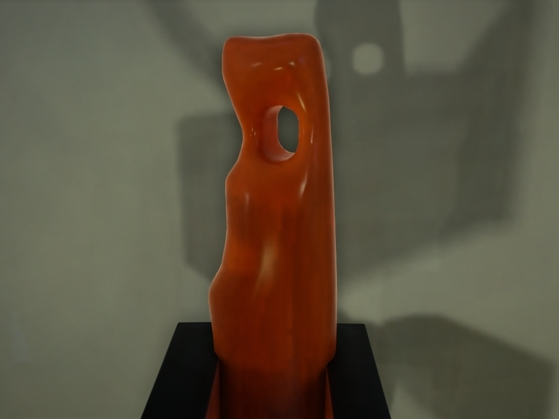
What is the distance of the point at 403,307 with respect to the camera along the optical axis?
0.388 ft

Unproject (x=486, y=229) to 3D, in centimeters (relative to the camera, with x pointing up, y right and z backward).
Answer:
(-0.4, 4.0, -11.3)

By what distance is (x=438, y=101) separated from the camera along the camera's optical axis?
106 mm

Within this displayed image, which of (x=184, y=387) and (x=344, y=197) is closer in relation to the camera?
(x=184, y=387)

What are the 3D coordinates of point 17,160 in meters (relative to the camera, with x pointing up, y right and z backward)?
(0.009, -0.049, -0.111)

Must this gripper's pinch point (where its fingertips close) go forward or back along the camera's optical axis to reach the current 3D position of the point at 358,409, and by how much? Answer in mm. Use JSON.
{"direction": "back", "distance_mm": 24}

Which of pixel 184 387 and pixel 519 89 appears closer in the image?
pixel 184 387

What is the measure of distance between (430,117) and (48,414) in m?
0.100

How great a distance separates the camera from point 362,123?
0.108 meters

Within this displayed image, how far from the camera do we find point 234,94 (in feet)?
0.238

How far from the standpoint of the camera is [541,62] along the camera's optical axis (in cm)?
10.4

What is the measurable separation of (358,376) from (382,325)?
4.6 cm

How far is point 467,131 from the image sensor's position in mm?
108

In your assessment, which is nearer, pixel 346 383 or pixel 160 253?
pixel 346 383

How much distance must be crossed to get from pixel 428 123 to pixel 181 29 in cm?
4.8

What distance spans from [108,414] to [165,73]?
73mm

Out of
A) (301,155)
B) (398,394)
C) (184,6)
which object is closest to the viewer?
(301,155)

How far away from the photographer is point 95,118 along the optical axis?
0.108 meters

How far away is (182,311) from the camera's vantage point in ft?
0.391

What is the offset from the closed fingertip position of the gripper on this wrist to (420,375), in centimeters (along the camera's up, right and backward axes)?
(-0.8, 3.0, -3.1)

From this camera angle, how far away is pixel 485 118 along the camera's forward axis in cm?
10.7

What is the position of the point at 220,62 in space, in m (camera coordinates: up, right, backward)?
(0.026, -0.010, -0.105)

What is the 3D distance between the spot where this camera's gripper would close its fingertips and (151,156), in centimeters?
4.7

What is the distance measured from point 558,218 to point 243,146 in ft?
0.230

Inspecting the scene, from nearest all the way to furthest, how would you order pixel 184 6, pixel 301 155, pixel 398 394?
pixel 301 155 → pixel 184 6 → pixel 398 394

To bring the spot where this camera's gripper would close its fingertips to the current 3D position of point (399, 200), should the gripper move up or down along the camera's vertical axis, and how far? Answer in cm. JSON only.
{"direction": "up", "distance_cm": 2.8}
